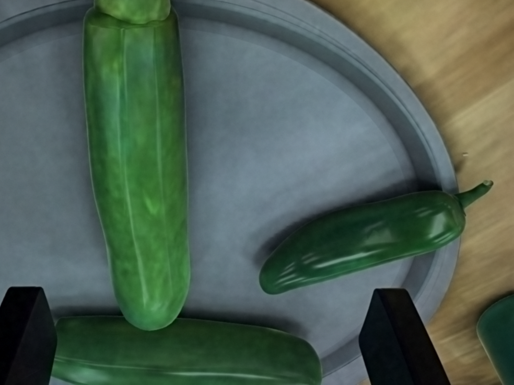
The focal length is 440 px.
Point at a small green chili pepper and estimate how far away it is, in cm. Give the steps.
Position in the image: (305, 250)
Edges: (262, 265), (466, 207)
Size in pixels = sqrt((466 - 262)^2 + (265 - 207)^2) = 212 px
Actual size ≈ 10.3 cm
Distance = focal length * actual size / size in pixels = 440 * 10.3 / 212 = 21.4 cm
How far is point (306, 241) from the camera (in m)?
0.229
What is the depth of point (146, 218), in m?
0.188
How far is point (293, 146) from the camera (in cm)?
21.5
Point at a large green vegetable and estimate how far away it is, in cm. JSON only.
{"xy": [134, 29], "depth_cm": 14.2}
